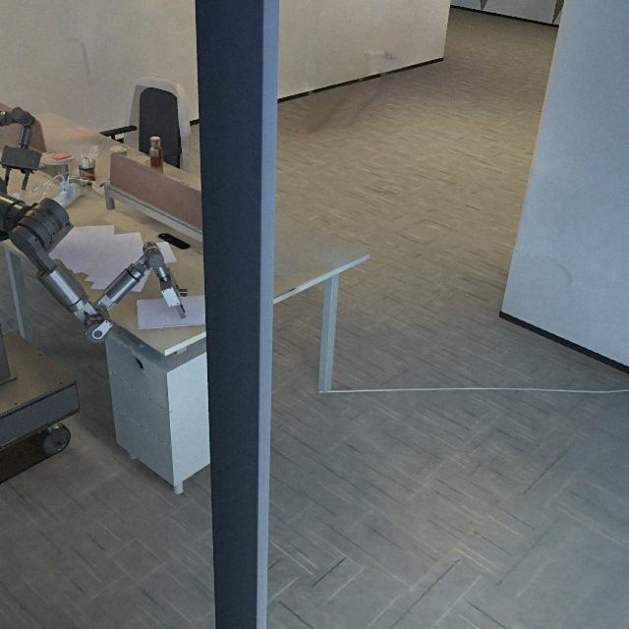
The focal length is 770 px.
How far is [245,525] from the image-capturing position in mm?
1473

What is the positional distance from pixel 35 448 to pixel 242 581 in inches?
85.59

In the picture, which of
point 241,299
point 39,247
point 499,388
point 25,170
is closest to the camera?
point 241,299

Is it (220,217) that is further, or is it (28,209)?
(28,209)

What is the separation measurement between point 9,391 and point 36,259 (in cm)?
84.2

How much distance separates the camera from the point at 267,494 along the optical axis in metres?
1.602

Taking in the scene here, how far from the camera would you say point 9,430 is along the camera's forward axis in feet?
10.086

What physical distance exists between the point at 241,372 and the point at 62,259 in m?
2.339

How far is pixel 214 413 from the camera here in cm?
133.7

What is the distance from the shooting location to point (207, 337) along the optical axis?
4.119 feet

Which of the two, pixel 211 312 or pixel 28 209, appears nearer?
pixel 211 312

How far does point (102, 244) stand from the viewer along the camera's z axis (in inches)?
138.78

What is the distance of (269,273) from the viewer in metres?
1.294

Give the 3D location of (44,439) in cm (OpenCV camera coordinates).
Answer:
(-117.1, 54.4, 332.7)

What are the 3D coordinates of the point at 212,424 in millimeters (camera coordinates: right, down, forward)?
(-179, 193, 1350)

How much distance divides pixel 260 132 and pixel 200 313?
2028 millimetres

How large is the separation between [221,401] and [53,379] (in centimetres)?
211.5

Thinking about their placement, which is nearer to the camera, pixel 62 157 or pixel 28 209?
pixel 28 209

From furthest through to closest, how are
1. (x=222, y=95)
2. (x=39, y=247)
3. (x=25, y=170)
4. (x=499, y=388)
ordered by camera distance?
1. (x=499, y=388)
2. (x=25, y=170)
3. (x=39, y=247)
4. (x=222, y=95)

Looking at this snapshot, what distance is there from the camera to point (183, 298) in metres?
3.136

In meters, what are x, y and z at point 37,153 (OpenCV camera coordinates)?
(-1.230, -0.715, 3.408)

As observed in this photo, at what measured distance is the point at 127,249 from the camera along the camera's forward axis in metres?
3.500

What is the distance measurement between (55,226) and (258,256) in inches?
62.38
